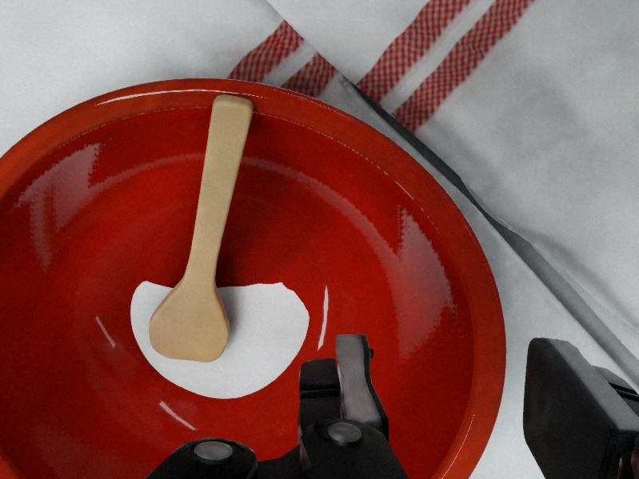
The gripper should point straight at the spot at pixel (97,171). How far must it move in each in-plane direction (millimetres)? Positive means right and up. (-86, 22)
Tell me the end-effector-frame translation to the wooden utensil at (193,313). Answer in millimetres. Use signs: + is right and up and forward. (-59, -27, 103)
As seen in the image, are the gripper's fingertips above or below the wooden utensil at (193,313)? below
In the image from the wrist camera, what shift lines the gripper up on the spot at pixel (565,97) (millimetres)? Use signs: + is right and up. (54, 43)
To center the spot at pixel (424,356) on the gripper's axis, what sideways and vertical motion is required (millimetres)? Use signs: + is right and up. (12, -32)
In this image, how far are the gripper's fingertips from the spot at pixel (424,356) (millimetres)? 91
